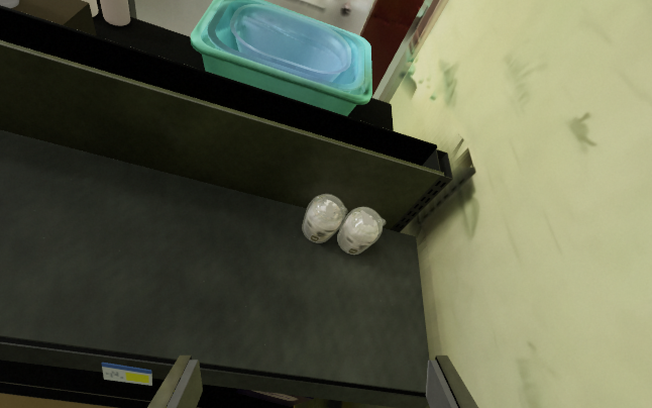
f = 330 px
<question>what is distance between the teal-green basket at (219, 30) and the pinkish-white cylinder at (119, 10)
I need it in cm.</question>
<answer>32.5 centimetres</answer>
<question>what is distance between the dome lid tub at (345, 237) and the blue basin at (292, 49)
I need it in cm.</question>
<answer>49.8 centimetres</answer>
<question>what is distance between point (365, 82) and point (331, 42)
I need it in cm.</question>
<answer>16.0 centimetres</answer>
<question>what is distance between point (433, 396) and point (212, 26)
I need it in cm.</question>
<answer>72.7 centimetres</answer>
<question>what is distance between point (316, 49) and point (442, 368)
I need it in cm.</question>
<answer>82.5 centimetres</answer>
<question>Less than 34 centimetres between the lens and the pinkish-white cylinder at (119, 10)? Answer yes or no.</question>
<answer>no</answer>
